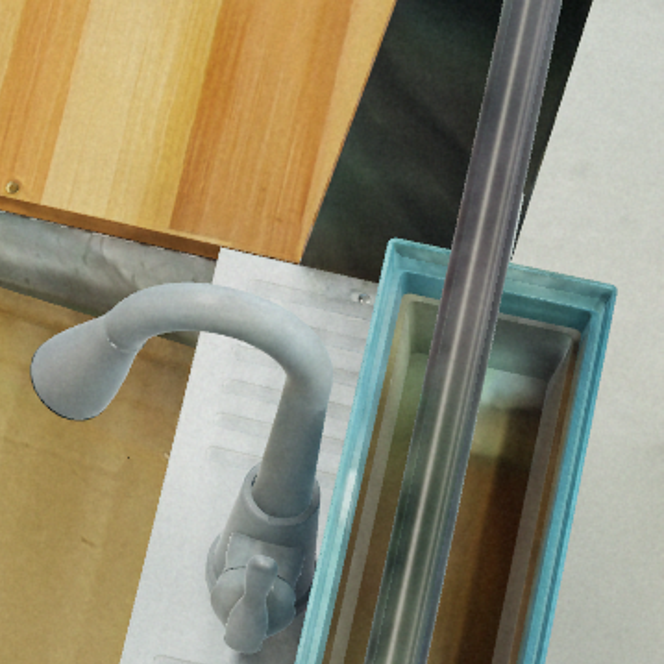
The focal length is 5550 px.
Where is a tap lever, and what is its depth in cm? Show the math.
Pixel: (267, 596)
Opposite edges: (220, 623), (288, 586)
Size in pixels = sqrt((288 - 220)^2 + (623 - 586)^2) = 77 px
True size: about 3.3 cm
Distance = focal length * true size / size in pixels = 5550 * 3.3 / 77 = 237.9 cm
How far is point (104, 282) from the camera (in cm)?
258.2
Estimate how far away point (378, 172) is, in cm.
245.9
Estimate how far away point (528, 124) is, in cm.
197.7
